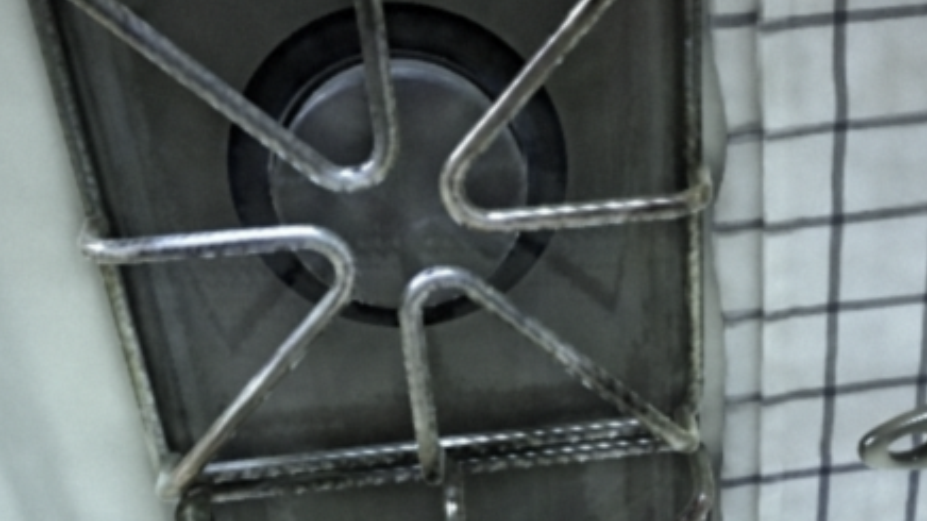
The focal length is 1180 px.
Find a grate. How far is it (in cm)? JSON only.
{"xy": [430, 456], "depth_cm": 43.4}
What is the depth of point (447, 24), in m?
0.41
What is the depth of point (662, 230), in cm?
44.6
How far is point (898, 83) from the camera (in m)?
0.41
